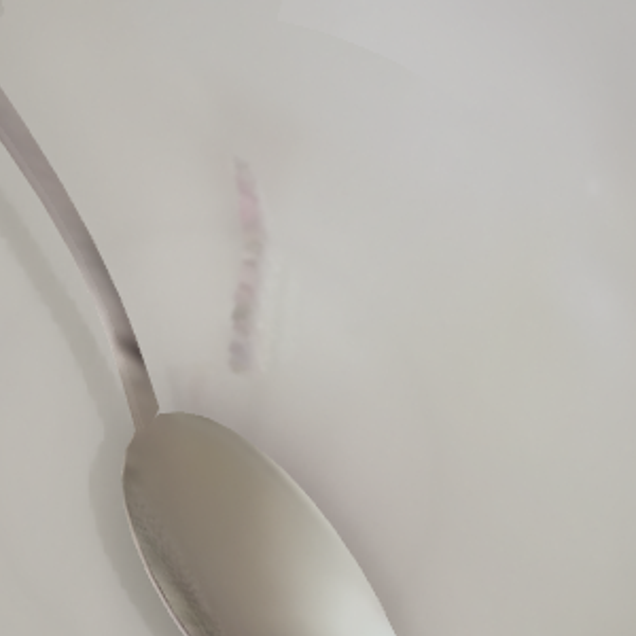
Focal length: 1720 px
- What's the range from the camera to the spot at column 56, row 514, in mm?
- 241 mm from the camera.
- Estimate the distance between the camera and the spot at column 77, row 230. Use mm.
- Approximately 221 mm.
- The spot at column 249, row 24 to the spot at column 634, row 524, how far, in mm?
- About 93 mm apart.
